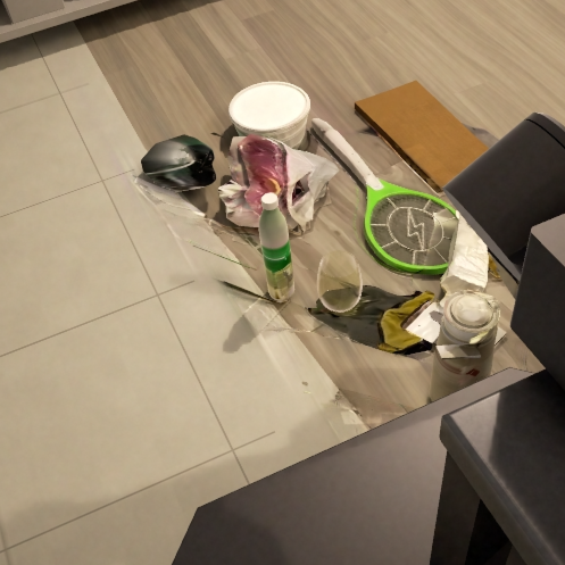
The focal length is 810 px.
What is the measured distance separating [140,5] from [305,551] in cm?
187.0

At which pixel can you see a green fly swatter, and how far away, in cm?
(418, 222), 168.3 cm

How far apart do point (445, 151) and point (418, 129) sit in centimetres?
9.9

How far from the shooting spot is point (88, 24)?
235.0 centimetres

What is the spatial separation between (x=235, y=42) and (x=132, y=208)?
674 mm

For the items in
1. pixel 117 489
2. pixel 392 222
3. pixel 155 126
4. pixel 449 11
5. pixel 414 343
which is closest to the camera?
pixel 117 489

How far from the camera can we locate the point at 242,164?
1750 mm

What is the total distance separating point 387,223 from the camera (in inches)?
66.46

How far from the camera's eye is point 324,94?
2.031m

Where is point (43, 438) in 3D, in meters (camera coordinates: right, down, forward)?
(-0.426, 0.278, 1.424)

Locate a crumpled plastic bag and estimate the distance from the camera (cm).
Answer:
(291, 179), 166.0 cm

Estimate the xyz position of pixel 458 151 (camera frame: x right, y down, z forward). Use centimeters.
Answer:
(39.0, -28.9, 180.6)

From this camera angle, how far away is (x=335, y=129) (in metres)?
1.937

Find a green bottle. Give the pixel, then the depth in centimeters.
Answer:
[281,246], 148.1 centimeters

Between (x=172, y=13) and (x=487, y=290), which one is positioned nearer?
(x=487, y=290)

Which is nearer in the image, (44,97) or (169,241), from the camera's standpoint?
(169,241)

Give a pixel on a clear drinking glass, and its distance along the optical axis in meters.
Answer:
(345, 268), 1.567 meters

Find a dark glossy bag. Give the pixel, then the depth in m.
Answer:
[182,158], 1.756 m

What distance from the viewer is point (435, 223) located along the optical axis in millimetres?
1677

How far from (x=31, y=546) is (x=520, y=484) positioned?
3.084 feet

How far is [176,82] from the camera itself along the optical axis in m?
2.120

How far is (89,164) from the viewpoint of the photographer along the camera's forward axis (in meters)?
1.925
